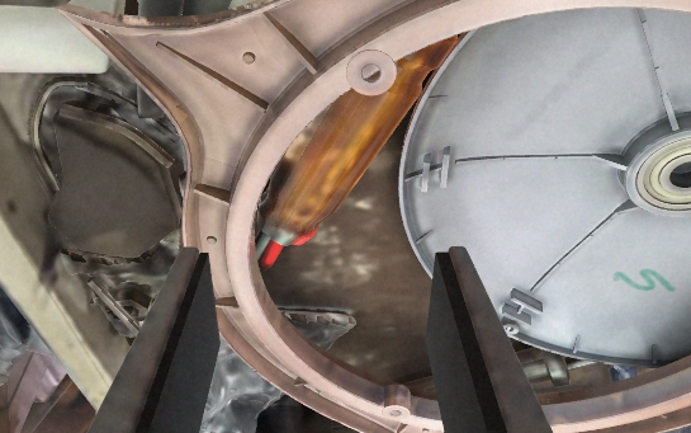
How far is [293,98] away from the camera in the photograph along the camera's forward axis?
0.491ft

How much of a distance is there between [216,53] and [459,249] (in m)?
0.081

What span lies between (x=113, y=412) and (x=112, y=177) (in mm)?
137

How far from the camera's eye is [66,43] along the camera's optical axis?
0.167 m

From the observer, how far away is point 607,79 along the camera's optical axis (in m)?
0.188

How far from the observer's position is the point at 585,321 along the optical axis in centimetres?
26.1

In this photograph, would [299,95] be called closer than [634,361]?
Yes

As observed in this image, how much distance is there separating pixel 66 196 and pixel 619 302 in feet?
0.781

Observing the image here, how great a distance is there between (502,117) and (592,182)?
5.0 centimetres

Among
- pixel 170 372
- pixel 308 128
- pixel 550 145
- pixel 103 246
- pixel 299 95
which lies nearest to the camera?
pixel 170 372

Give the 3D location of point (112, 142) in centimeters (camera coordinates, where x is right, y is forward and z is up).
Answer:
(-8.3, 19.7, 2.6)

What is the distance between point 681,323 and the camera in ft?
0.830

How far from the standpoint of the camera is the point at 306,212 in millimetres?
196

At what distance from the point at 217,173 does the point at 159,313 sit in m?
0.077

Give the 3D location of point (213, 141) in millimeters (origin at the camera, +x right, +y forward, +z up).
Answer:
(-40, 170, 23)

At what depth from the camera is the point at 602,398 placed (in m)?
0.254

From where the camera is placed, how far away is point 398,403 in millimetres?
252

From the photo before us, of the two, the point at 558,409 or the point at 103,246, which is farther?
the point at 558,409

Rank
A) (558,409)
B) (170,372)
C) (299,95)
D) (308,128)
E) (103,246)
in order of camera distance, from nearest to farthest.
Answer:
1. (170,372)
2. (299,95)
3. (308,128)
4. (103,246)
5. (558,409)

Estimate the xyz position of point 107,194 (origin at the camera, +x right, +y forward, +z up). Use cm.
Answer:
(-9.1, 21.3, 0.8)

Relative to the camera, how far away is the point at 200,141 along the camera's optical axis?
0.555 feet

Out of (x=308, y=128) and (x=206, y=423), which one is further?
(x=206, y=423)

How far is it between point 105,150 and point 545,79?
0.154 metres
